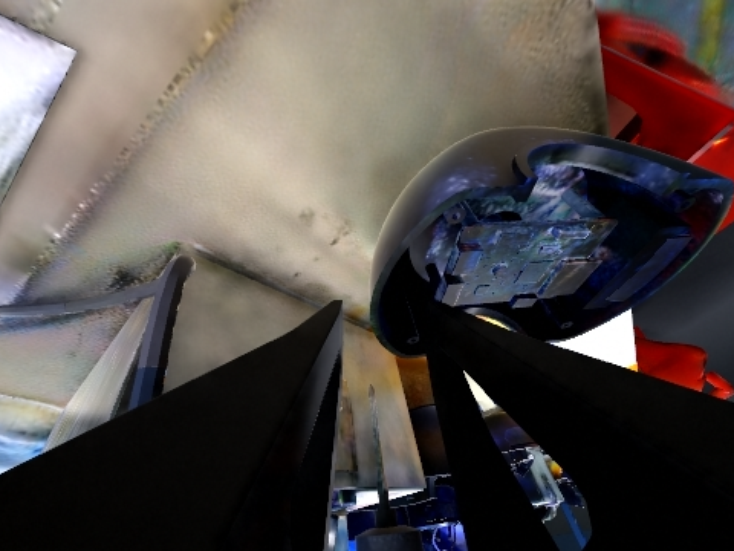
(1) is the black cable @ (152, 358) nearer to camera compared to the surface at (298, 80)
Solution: yes
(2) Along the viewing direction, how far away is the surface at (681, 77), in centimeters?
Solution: 88.0 centimeters
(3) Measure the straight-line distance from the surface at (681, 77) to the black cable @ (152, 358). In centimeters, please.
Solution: 136.2 centimeters
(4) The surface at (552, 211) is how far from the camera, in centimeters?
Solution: 11.4 centimeters
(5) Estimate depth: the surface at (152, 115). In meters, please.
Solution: 0.081 meters
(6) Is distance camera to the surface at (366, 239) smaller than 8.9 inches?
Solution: yes
